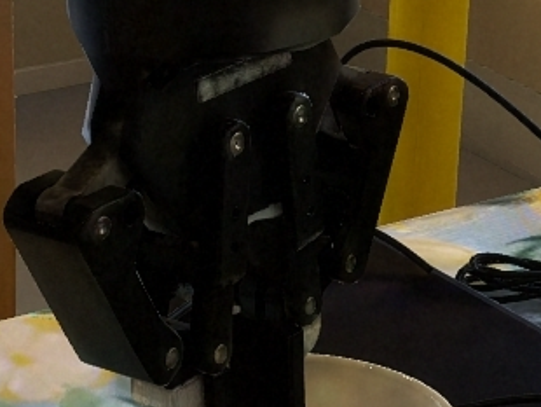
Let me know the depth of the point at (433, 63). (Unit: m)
1.816 m from the camera.
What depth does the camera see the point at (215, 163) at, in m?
The camera is 0.571 m from the point at (215, 163).
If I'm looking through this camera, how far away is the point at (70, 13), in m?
Looks like 0.567 m.
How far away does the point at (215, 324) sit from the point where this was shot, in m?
I'd estimate 0.587 m.
